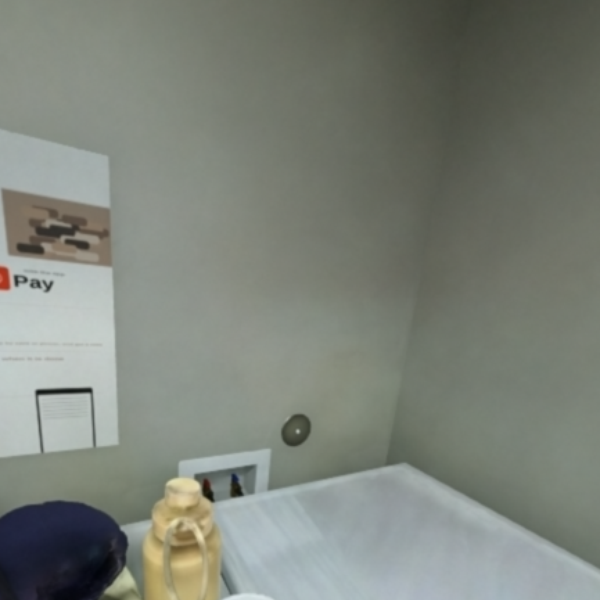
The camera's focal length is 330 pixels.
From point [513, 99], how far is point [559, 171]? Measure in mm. 247mm.
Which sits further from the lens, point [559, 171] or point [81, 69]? Point [559, 171].
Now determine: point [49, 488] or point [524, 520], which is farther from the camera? Point [524, 520].
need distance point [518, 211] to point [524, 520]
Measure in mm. 798mm.
